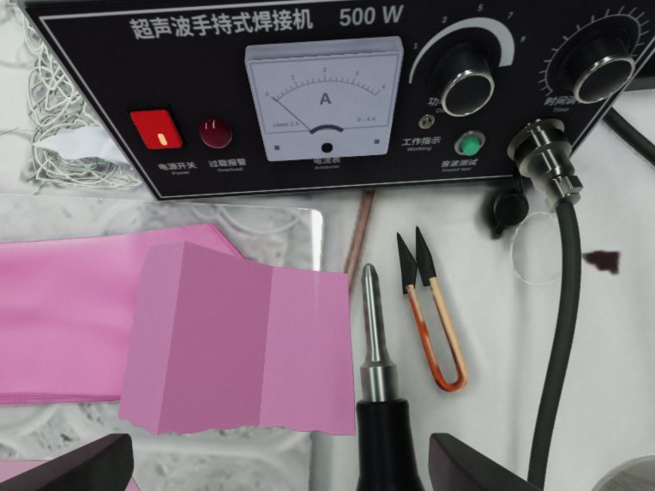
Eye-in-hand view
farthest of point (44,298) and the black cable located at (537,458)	Point (44,298).
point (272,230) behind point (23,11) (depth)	91mm.
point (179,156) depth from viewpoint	204mm.
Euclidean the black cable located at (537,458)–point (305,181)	194mm.
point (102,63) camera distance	159mm.
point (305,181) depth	227mm.
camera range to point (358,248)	235mm.
